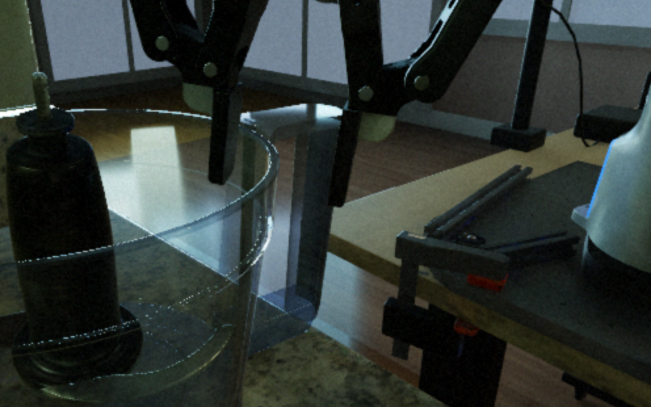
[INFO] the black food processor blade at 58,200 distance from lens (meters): 0.22
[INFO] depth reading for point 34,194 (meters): 0.21
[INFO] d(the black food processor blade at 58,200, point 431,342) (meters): 0.43
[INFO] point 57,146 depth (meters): 0.22
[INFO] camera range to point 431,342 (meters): 0.56
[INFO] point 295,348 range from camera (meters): 0.35
